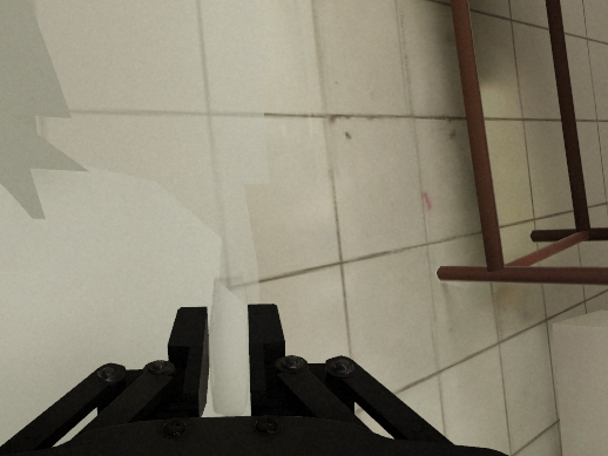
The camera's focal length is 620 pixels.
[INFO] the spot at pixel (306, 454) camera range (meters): 0.10
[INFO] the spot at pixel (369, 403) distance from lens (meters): 0.12
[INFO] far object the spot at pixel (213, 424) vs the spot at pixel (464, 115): spot at pixel (464, 115)
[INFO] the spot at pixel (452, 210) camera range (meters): 1.84
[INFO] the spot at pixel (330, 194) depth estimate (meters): 1.46
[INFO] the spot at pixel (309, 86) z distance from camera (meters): 1.42
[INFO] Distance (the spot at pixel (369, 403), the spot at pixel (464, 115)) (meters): 1.91
